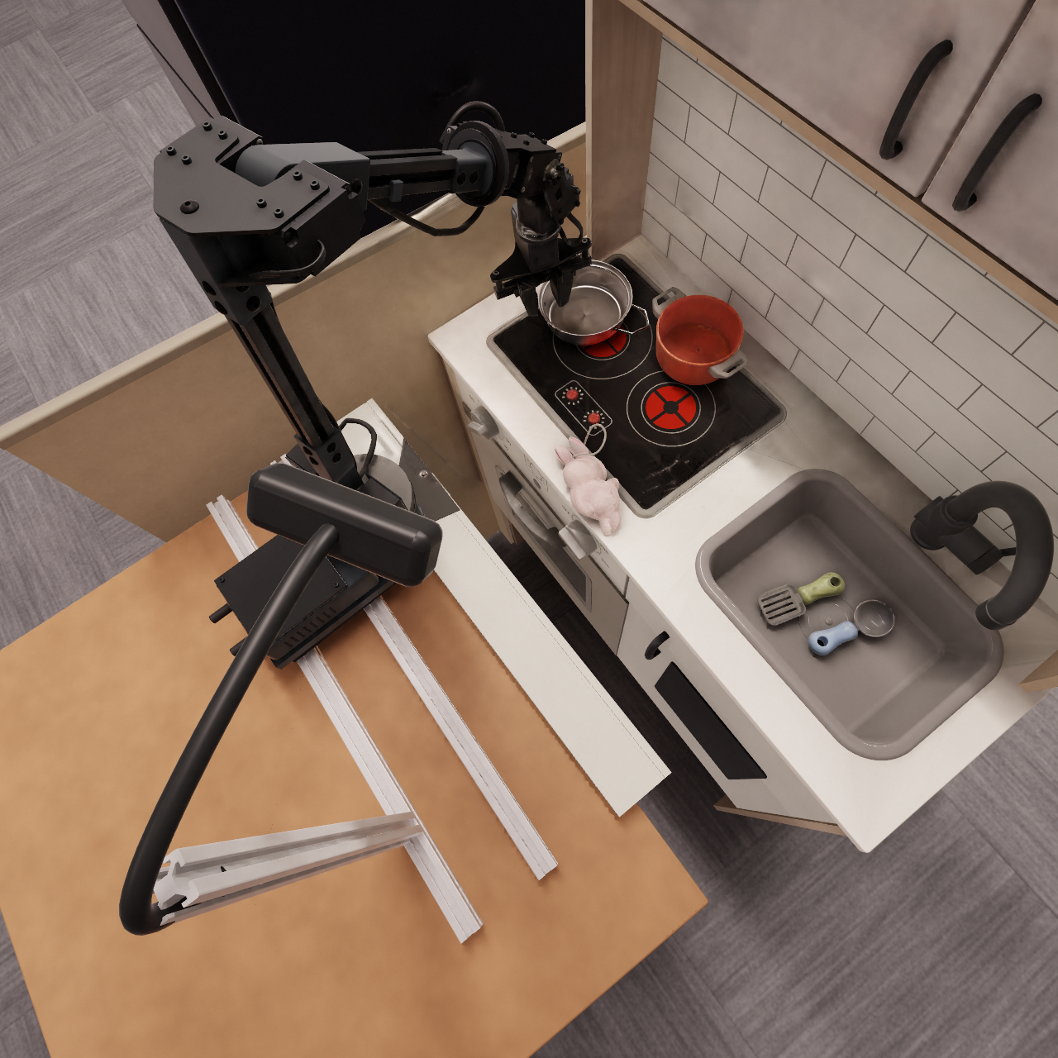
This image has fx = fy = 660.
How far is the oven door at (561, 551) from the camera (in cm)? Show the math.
Real size ~ 33.0 cm
Edge pixels: (473, 439), (623, 629)
Size in pixels = sqrt((623 - 473)**2 + (629 - 439)**2) = 242 px
Distance = focal length * real size / size in pixels = 660 * 33.0 / 242 = 90.0 cm
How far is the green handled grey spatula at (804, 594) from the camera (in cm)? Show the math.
Real size ~ 8.4 cm
Edge pixels: (762, 612), (842, 579)
Size in pixels = sqrt((842 - 762)**2 + (612 - 579)**2) = 87 px
Distance = focal length * real size / size in pixels = 660 * 8.4 / 87 = 63.7 cm
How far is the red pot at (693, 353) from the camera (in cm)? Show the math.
Real size ~ 9.1 cm
Edge pixels: (697, 295), (704, 384)
Size in pixels = sqrt((704 - 697)**2 + (384 - 295)**2) = 89 px
Distance = focal length * real size / size in pixels = 660 * 9.1 / 89 = 67.5 cm
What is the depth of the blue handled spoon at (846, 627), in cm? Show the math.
Real size ~ 8.5 cm
Edge pixels: (808, 640), (892, 612)
Size in pixels = sqrt((892 - 808)**2 + (640 - 612)**2) = 89 px
Distance = focal length * real size / size in pixels = 660 * 8.5 / 89 = 63.0 cm
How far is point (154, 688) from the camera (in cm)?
66.3
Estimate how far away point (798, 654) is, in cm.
63.8
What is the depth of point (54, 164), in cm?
183.9
